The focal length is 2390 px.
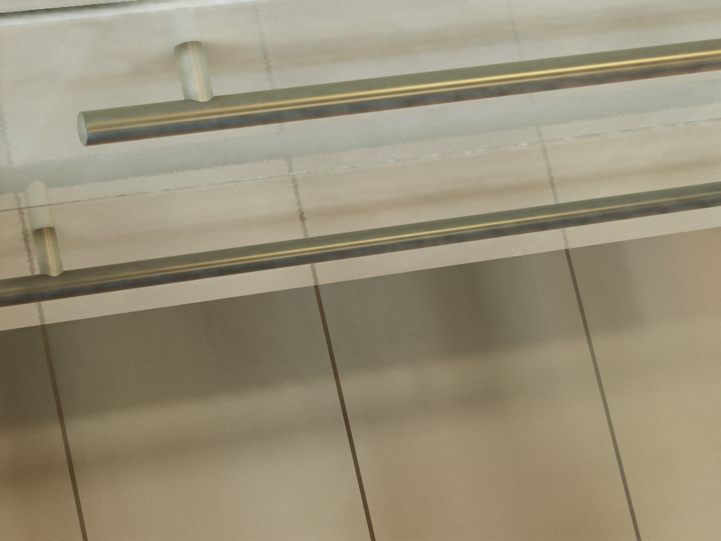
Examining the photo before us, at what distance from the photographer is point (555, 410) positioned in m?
1.722

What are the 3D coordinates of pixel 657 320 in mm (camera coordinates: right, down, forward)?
(219, 37, 1770)

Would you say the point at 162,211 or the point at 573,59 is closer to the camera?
the point at 573,59

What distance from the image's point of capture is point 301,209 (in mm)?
1129

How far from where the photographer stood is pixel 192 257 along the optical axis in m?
1.074

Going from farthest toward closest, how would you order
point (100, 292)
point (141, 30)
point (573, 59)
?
1. point (100, 292)
2. point (573, 59)
3. point (141, 30)

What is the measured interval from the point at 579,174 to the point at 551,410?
554 mm

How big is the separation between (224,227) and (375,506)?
562 mm

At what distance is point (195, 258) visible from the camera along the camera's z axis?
107.4 cm

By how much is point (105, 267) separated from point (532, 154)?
21.1 cm

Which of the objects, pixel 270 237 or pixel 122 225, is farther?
pixel 270 237

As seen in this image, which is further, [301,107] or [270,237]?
[270,237]

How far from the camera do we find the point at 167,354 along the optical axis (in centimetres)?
163.8

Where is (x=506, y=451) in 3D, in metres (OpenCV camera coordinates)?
(0.104, 0.128, 1.700)

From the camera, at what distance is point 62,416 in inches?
63.03

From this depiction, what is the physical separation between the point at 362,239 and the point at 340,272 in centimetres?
19.0

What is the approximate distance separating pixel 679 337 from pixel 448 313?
0.183m

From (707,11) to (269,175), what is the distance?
215 millimetres

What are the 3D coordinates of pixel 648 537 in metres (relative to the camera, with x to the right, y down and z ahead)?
(0.206, 0.192, 1.717)

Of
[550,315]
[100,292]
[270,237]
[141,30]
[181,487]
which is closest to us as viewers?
[141,30]

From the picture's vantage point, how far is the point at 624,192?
4.110 ft

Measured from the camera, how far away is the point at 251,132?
97.5cm

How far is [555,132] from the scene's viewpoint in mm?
1091
